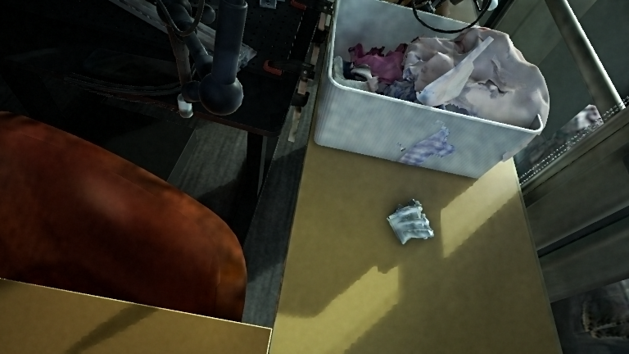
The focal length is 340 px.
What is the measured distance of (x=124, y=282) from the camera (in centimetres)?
73.5

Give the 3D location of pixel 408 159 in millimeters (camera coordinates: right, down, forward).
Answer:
(183, -34, 669)

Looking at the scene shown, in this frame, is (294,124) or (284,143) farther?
(284,143)

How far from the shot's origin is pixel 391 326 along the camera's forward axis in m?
0.509

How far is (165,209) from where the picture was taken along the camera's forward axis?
1.722ft

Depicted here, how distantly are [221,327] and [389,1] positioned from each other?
0.985 metres

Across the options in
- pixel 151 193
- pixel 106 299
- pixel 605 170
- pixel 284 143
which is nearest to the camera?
pixel 106 299

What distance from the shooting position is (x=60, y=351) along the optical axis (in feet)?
1.352

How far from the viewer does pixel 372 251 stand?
22.38 inches

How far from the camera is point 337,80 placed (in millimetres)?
604

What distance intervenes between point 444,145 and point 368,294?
0.979 feet

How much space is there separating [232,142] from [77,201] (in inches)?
38.11

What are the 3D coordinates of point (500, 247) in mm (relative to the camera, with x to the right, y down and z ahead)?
(340, 128, 627)

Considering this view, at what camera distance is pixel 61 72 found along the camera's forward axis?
2.040ft

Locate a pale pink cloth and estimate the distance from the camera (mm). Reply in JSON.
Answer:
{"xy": [486, 76], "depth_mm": 597}

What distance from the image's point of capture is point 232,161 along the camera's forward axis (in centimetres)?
149.6

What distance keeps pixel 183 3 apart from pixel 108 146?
1055mm

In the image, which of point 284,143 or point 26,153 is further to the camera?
point 284,143
